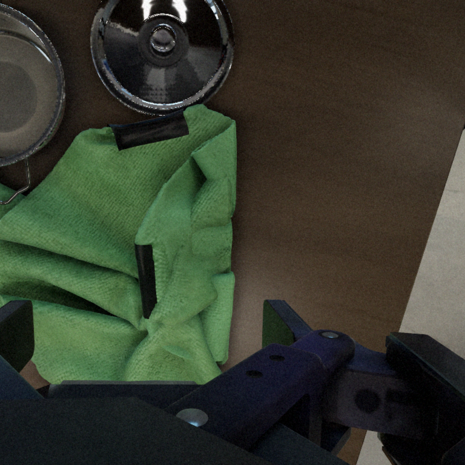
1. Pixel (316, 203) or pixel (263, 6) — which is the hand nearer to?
pixel (316, 203)
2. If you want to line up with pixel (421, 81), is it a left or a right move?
right
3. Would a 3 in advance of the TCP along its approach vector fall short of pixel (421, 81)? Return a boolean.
true
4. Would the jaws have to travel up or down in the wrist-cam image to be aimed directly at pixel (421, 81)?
up
